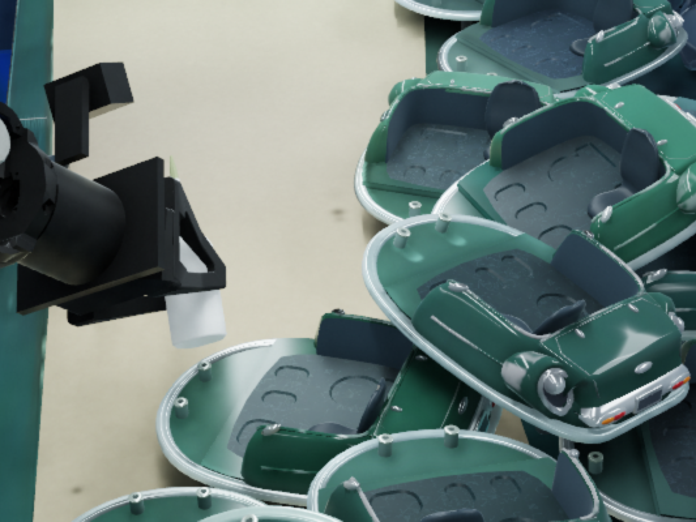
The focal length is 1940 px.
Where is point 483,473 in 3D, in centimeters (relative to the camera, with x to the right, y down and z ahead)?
(7.0, 11.0, 100.3)

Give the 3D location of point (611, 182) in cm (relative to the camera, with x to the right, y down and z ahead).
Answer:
(16.6, -5.0, 121.8)

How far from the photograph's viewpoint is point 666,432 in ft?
3.571

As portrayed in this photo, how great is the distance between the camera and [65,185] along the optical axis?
3.343 feet

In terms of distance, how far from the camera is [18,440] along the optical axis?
1.168 metres

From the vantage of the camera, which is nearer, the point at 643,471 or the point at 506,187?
the point at 643,471

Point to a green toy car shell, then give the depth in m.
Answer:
(567, 366), 1.022 m

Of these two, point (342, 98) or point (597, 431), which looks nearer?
point (597, 431)

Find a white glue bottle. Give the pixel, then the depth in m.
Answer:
(203, 317), 1.119 m

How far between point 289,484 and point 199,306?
127 millimetres

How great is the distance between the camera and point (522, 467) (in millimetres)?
1008

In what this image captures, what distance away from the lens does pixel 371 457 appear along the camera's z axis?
102.1cm

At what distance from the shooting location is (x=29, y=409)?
3.917 ft

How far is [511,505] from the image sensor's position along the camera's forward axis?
3.206 ft

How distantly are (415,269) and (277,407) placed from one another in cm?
11.3

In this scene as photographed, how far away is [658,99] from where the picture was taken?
1.226m

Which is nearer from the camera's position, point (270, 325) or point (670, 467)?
point (670, 467)

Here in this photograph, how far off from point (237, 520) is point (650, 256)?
36.5 centimetres

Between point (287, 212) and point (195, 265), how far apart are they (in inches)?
9.92
